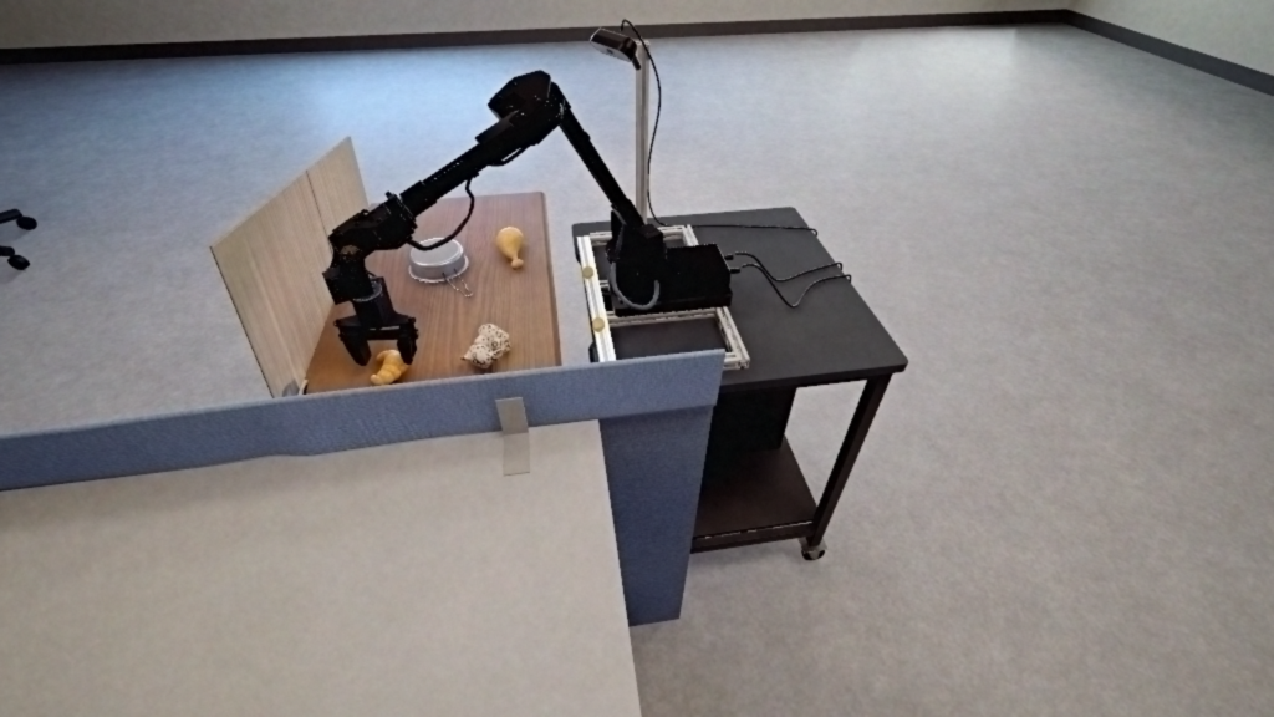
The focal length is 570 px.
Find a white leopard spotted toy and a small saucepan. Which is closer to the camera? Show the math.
White leopard spotted toy: pixel (498, 339), depth ~ 79.8 cm
Small saucepan: pixel (453, 260), depth ~ 94.4 cm
Compare the depths: 79.8 < 94.4
Closer to the camera: white leopard spotted toy
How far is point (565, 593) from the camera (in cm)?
54.5
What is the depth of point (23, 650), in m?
0.505
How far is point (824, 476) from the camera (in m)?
1.521
